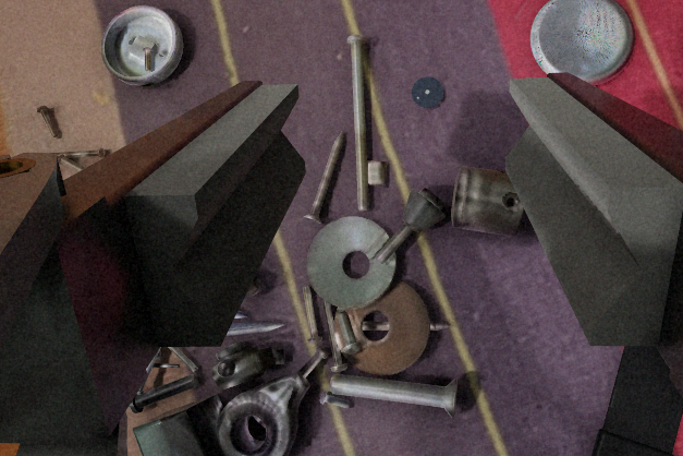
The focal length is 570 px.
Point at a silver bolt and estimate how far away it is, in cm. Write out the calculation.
Pixel: (446, 393)
Edge pixels: (345, 395), (456, 398)
Apparent size = sqrt((456 - 345)^2 + (398 - 395)^2) = 111 px
True size ≈ 3.4 cm
Distance from the camera = focal length * true size / apparent size = 570 * 3.4 / 111 = 17.5 cm
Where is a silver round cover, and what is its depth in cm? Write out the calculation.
Pixel: (588, 51)
Edge pixels: (532, 22), (633, 48)
Apparent size = sqrt((633 - 532)^2 + (48 - 22)^2) = 104 px
True size ≈ 3.2 cm
Distance from the camera = focal length * true size / apparent size = 570 * 3.2 / 104 = 17.5 cm
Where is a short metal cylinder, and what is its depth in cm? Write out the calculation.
Pixel: (488, 188)
Edge pixels: (484, 232), (493, 170)
Apparent size = sqrt((493 - 484)^2 + (232 - 170)^2) = 63 px
True size ≈ 1.8 cm
Distance from the camera = focal length * true size / apparent size = 570 * 1.8 / 63 = 16.3 cm
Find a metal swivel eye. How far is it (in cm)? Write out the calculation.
Pixel: (234, 443)
Edge pixels: (263, 383), (295, 437)
Apparent size = sqrt((295 - 263)^2 + (437 - 383)^2) = 63 px
True size ≈ 1.8 cm
Distance from the camera = focal length * true size / apparent size = 570 * 1.8 / 63 = 16.3 cm
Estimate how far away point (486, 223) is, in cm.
16.3
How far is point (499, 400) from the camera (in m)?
0.17
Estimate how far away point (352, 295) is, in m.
0.17
